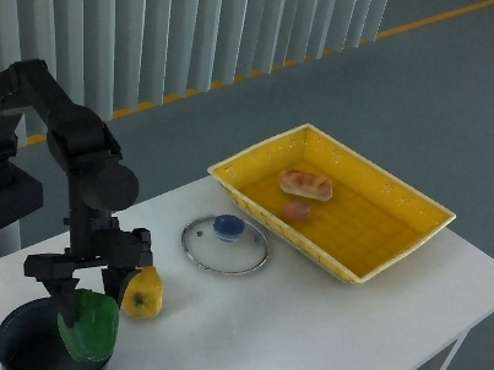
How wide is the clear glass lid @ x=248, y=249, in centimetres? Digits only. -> 17
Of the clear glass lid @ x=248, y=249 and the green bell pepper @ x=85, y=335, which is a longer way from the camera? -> clear glass lid
